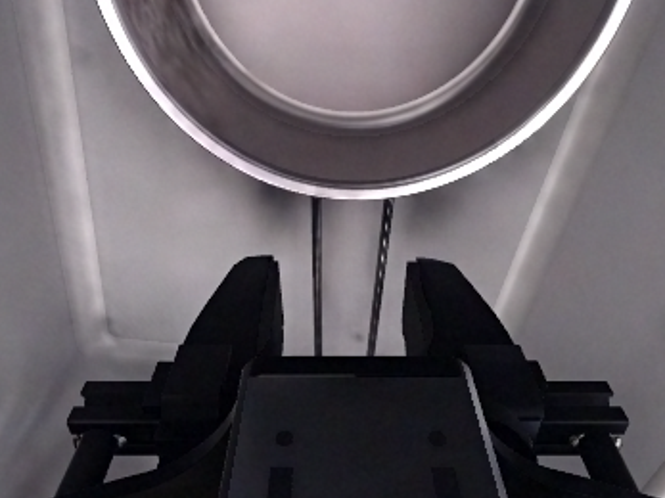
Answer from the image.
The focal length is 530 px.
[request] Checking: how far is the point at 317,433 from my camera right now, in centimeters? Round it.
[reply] Maybe 6 centimeters.
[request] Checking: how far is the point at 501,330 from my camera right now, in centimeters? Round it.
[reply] Maybe 10 centimeters.
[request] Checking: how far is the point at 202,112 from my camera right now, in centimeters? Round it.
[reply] Maybe 11 centimeters.
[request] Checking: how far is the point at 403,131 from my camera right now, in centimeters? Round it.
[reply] Maybe 13 centimeters.
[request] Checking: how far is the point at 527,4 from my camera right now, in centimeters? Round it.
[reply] Maybe 12 centimeters.
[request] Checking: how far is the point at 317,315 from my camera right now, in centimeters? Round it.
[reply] Maybe 14 centimeters.
